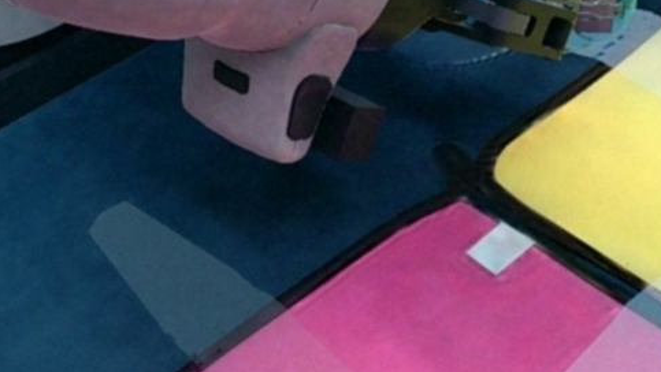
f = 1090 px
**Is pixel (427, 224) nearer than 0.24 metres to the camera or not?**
no

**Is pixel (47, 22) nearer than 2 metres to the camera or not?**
yes

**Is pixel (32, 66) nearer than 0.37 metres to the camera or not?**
no

